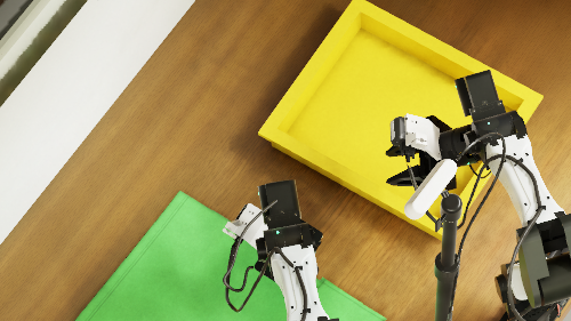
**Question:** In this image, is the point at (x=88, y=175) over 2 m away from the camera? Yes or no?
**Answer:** Yes.

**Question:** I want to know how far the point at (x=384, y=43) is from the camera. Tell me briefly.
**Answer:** I'd estimate 4.61 m.

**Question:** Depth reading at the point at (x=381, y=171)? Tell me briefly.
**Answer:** 4.51 m, roughly.

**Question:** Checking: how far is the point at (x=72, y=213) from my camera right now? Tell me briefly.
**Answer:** I'd estimate 4.50 m.

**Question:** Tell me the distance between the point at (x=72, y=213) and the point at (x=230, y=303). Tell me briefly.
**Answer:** They're about 0.40 m apart.

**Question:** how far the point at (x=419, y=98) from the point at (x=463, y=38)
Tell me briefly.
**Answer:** They're about 0.13 m apart.

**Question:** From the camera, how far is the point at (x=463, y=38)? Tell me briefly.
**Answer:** Maybe 4.61 m.

